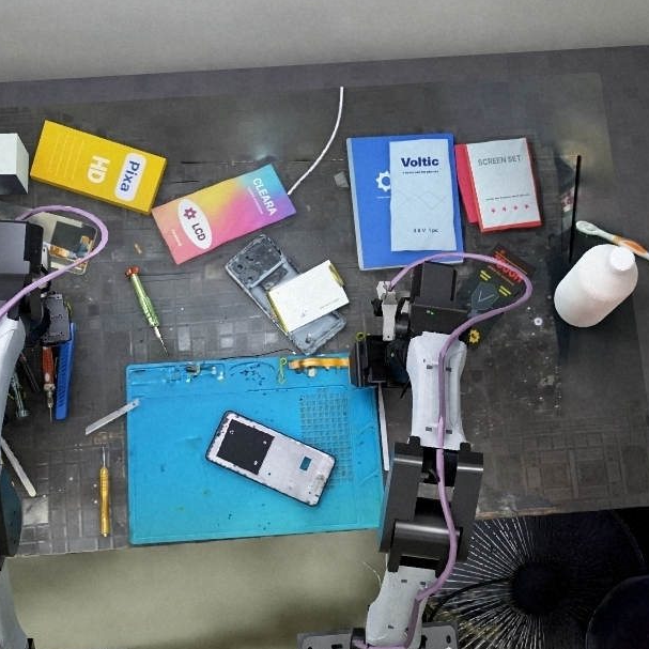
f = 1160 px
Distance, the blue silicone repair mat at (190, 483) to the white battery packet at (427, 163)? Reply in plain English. As the crow flies, the blue silicone repair mat at (190, 483) to the white battery packet at (427, 163) is 1.8 ft.
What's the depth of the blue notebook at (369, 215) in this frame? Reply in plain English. The distance between the lens and the blue notebook at (369, 215) is 5.4 ft.
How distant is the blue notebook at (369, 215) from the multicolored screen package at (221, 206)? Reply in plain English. The estimated distance from the blue notebook at (369, 215) to the multicolored screen package at (221, 206) is 0.7 ft.
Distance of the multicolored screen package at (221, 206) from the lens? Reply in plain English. The z-distance from the camera to the multicolored screen package at (221, 206) is 5.4 ft.
